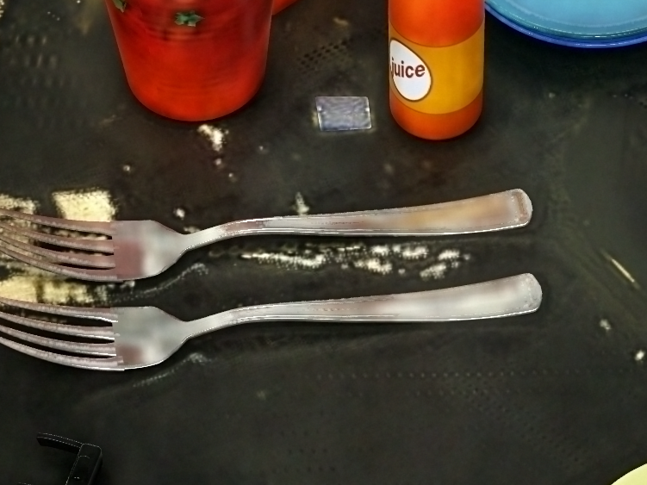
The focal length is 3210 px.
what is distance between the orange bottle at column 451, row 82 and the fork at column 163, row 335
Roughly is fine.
13cm
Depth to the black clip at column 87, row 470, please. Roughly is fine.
103cm
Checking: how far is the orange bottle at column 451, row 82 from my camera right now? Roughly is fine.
110cm
